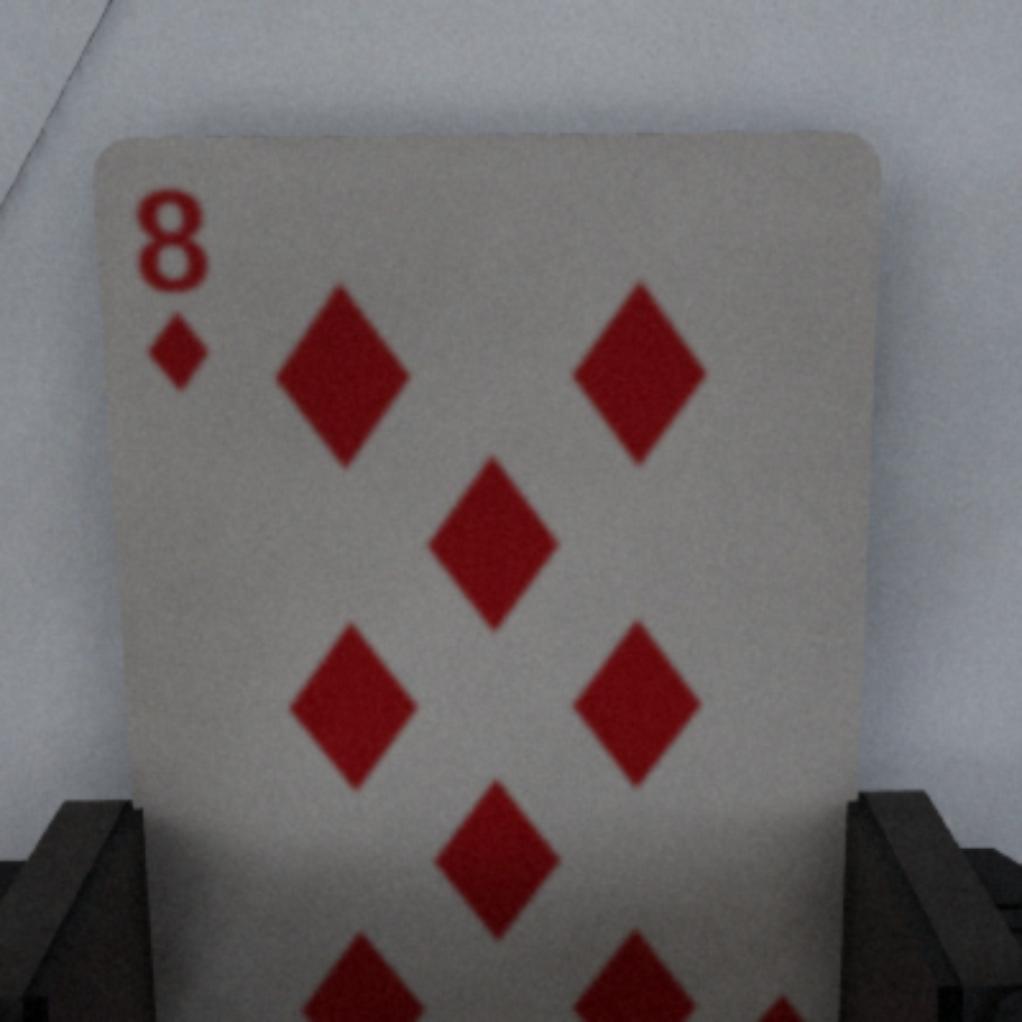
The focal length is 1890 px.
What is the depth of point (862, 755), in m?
0.178
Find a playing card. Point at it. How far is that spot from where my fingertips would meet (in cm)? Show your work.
Where the fingertips would meet: pixel (497, 919), depth ≈ 15.4 cm
Playing card: pixel (468, 599), depth ≈ 14.4 cm
Forward = object depth - fingertip depth = 14.4 - 15.4 = -1.0 cm
Right of the fingertips ≈ -0.2 cm
Down from the fingertips ≈ -2.7 cm
Total distance = √(forward² + right² + down²) = √((-1.0)² + (-0.2)² + (-2.7)²) = 2.9 cm
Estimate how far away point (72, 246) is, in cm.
16.7
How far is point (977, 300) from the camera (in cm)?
16.8
